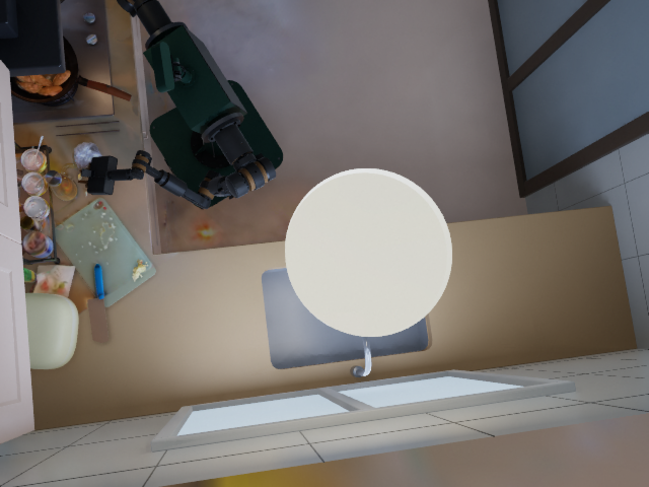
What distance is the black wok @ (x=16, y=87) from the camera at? 8.7 ft
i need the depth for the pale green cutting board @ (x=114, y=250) 8.9 ft
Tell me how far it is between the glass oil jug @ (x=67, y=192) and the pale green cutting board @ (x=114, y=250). 0.9 ft
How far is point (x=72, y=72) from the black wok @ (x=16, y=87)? 0.7 ft
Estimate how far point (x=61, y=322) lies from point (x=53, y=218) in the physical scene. 1.4 ft
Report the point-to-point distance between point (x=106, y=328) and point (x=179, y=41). 3.5 ft
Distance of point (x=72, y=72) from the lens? 8.9 ft
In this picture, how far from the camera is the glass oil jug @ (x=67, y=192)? 8.6 ft
